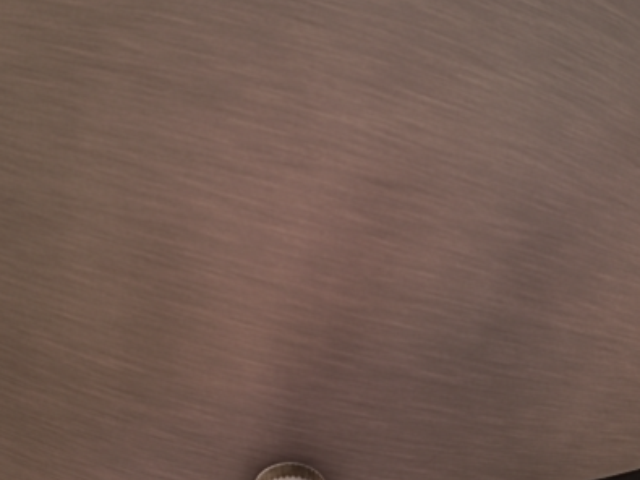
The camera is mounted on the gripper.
From this vantage point, how far off is the spot at (x=98, y=317)? Use millimetres. Answer: 173
Would you say the spot at (x=438, y=67) lies more than 130 millimeters from where the camera is? Answer: Yes
Estimate the camera's range to the spot at (x=253, y=109). Use millimetres. Answer: 167
